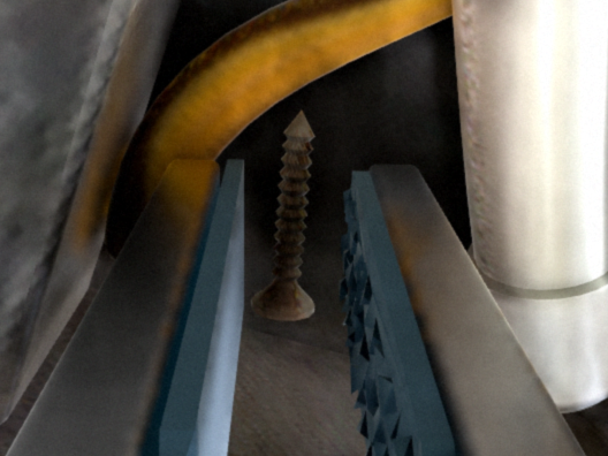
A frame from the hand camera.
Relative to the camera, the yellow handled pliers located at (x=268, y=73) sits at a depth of 90mm.
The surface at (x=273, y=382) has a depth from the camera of 114mm.
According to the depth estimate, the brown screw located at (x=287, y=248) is 101mm from the camera.
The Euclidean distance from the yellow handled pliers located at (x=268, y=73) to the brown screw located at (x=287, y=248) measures 24mm.
